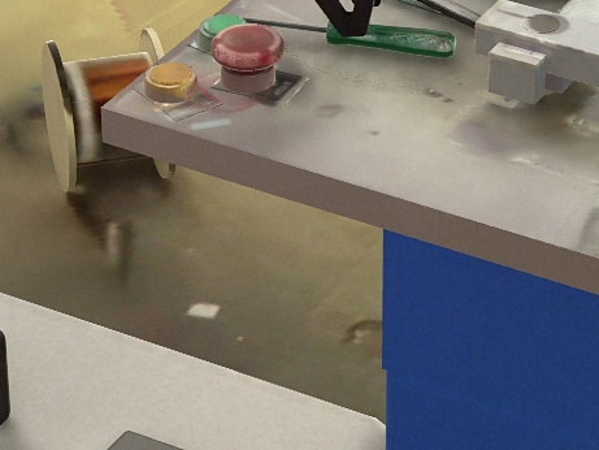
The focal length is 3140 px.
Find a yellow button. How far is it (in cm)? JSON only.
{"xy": [168, 78], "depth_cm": 171.2}
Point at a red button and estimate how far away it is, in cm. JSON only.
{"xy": [254, 43], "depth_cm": 171.5}
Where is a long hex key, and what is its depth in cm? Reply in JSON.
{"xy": [428, 3], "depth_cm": 179.9}
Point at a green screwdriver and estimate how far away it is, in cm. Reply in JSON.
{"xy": [403, 37], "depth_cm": 175.5}
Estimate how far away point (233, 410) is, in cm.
248.9
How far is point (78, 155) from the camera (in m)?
3.096
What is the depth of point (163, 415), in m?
2.482
